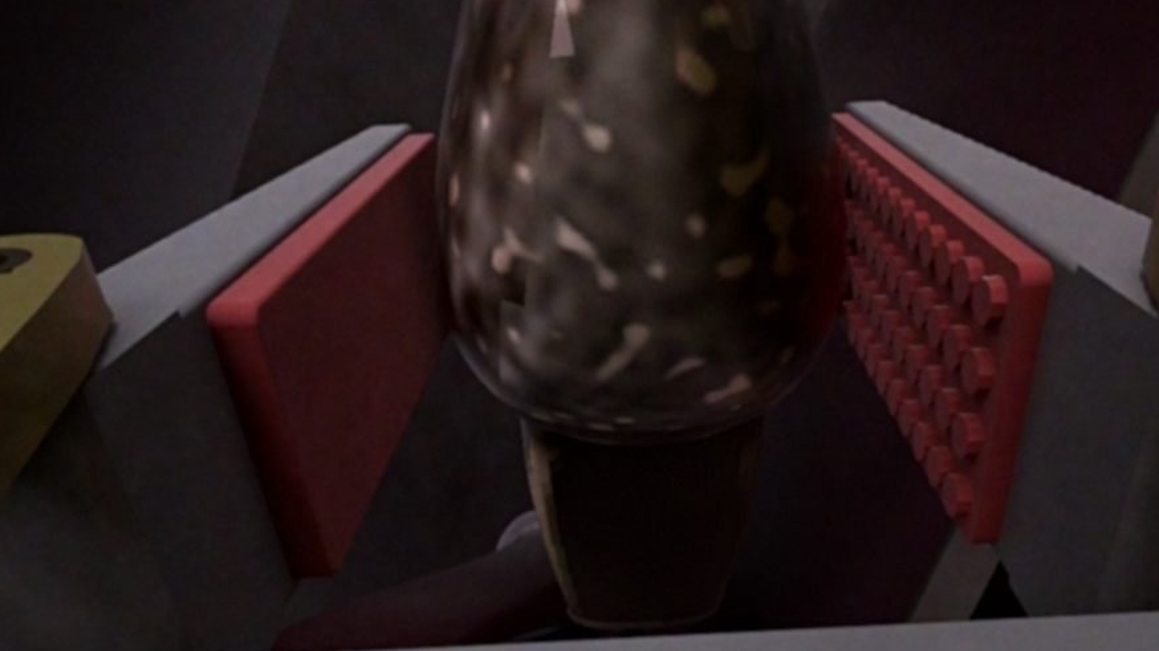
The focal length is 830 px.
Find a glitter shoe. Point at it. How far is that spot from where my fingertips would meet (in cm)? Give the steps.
Where the fingertips would meet: at (633, 212), depth ≈ 10.4 cm
Glitter shoe: at (573, 207), depth ≈ 6.9 cm
Ahead = object depth - fingertip depth = 6.9 - 10.4 = -3.5 cm
Right of the fingertips ≈ -0.4 cm
Down from the fingertips ≈ 0.8 cm
Straight-line distance = √(ahead² + right² + down²) = √((-3.5)² + (-0.4)² + 0.8²) = 3.6 cm
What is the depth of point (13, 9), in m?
0.114
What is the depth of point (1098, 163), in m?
0.129
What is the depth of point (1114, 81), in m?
0.132
